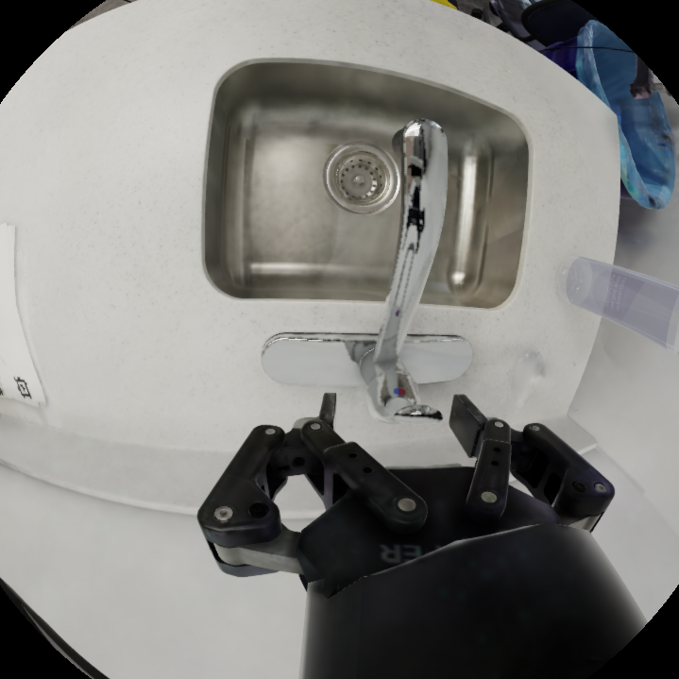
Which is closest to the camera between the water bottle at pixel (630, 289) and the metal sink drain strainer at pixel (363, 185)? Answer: water bottle
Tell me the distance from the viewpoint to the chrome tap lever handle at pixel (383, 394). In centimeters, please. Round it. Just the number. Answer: 22
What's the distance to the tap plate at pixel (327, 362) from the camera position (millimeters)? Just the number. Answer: 298
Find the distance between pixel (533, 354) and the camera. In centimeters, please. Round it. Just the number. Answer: 37
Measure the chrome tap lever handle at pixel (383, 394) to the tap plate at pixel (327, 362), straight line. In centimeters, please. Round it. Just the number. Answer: 9
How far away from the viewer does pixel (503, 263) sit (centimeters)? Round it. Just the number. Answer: 36
